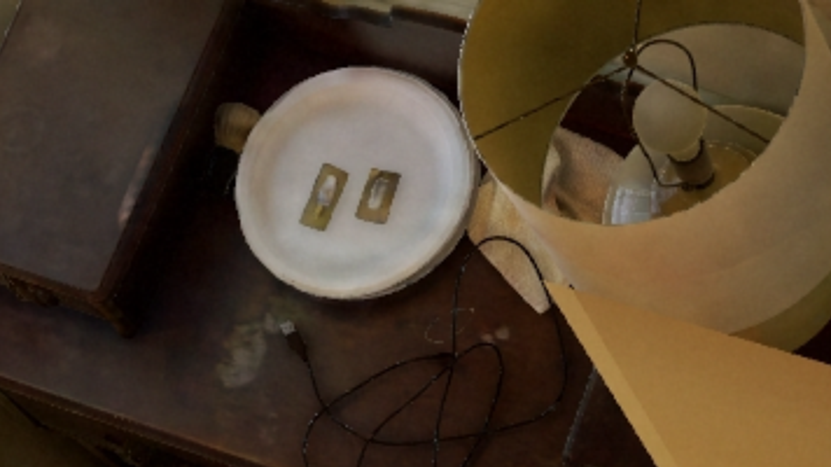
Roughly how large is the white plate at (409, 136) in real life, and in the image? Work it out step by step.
True size ≈ 25.5 cm
Edge pixels: (236, 182), (469, 182)
Size in the image = 469 - 236 = 233 px
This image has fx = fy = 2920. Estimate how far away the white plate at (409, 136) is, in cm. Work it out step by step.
Distance = focal length × true size / size in the image = 2920 × 25.5 / 233 = 319.6 cm
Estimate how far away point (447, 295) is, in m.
3.048
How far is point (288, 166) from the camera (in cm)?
312.5
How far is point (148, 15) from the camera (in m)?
3.120
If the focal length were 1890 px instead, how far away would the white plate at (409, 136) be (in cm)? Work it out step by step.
Distance = focal length × true size / size in the image = 1890 × 25.5 / 233 = 206.8 cm
